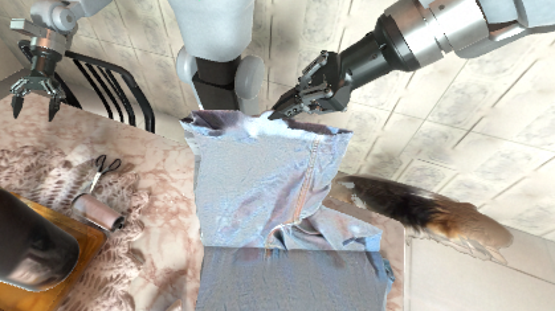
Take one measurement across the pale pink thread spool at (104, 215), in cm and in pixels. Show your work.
Physical span ≈ 13.6 cm
Edge pixels: (74, 199), (123, 225)
Span in pixels = √((123 - 74)² + (225 - 199)²) = 55 px
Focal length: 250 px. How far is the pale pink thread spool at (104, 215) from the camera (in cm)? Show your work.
Depth = focal length · physical span / span in pixels = 250 · 13.6 / 55 = 61.8 cm
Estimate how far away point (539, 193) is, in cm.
113.5
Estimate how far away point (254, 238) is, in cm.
55.8
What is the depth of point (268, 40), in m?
1.164
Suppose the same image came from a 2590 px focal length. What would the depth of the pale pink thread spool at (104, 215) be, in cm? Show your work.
Depth = focal length · physical span / span in pixels = 2590 · 13.6 / 55 = 640.4 cm
